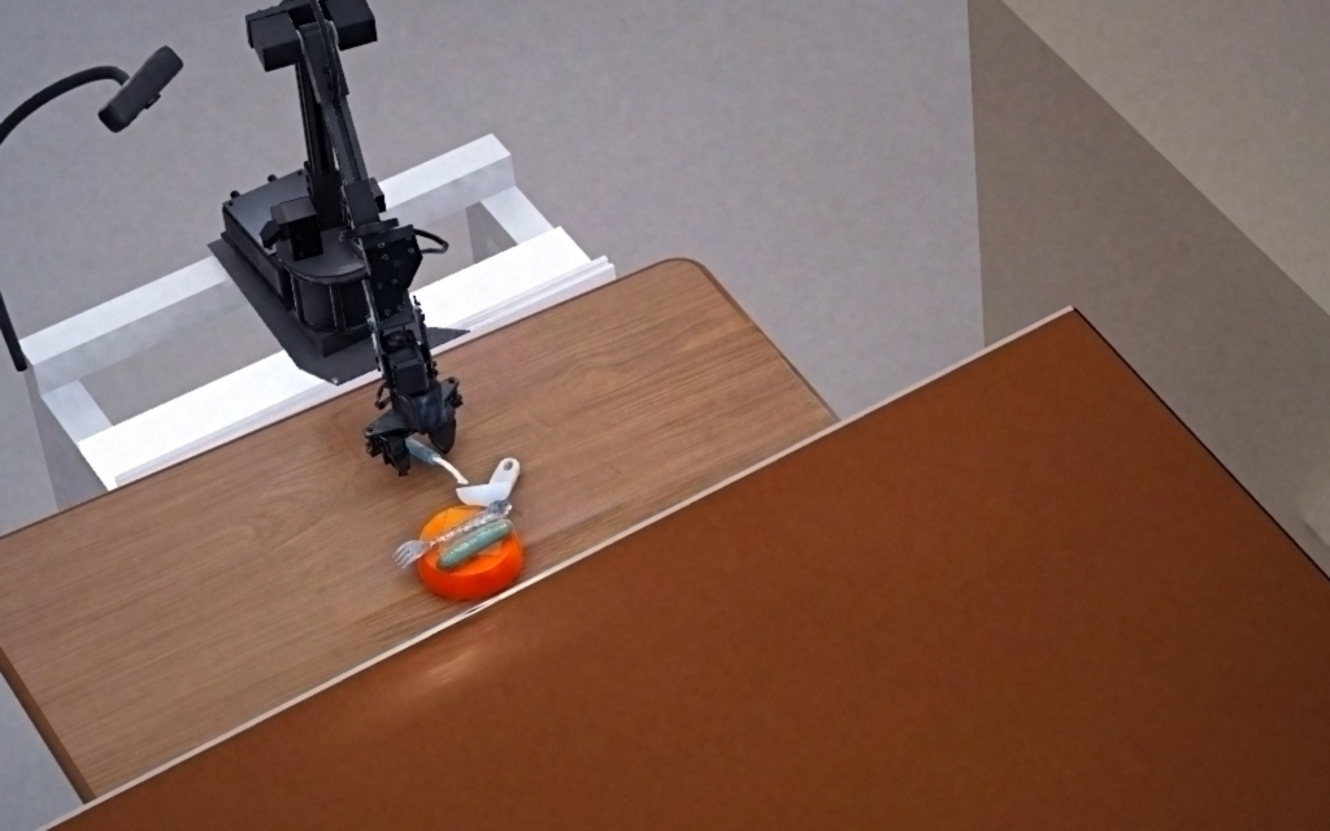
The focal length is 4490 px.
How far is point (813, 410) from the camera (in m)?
4.005
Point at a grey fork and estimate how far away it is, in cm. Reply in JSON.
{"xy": [416, 548], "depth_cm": 387.3}
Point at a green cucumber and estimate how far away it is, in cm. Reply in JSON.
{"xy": [470, 542], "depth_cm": 385.7}
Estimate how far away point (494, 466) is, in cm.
398.9
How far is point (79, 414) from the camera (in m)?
4.170
